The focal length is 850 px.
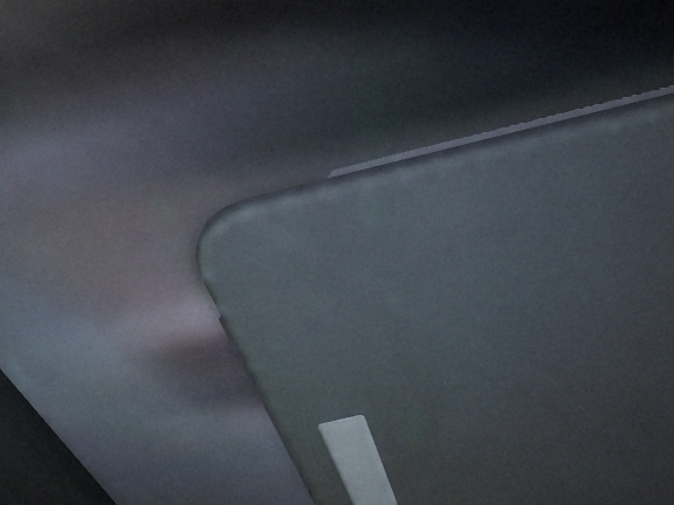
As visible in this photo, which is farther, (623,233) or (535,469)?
(535,469)

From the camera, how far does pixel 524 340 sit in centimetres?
40.5

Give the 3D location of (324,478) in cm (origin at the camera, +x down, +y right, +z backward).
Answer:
(12.6, -0.7, -47.3)

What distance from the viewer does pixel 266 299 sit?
36.8cm

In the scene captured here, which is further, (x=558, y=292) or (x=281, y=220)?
(x=558, y=292)

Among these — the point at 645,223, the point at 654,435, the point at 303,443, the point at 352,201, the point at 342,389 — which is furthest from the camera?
the point at 654,435

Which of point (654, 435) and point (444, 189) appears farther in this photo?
point (654, 435)

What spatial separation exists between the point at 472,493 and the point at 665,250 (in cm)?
20.4

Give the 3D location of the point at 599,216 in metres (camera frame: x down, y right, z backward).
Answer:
(-0.015, 0.109, -0.353)

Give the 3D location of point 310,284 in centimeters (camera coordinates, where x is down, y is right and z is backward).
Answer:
(1.4, -1.1, -36.4)

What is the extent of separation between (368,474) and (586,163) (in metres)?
0.225

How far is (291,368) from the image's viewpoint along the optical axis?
1.320ft

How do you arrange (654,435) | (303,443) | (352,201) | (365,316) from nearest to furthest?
(352,201), (365,316), (303,443), (654,435)

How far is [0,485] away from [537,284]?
0.320 m

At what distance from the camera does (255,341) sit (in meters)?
0.386

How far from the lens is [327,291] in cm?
36.8

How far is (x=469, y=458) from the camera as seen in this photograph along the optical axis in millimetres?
474

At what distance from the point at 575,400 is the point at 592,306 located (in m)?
0.074

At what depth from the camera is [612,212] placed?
0.352 m

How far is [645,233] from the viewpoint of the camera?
1.189 ft

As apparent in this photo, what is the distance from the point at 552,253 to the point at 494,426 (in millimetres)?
128

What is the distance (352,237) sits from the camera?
1.139ft

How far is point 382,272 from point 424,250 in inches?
0.82
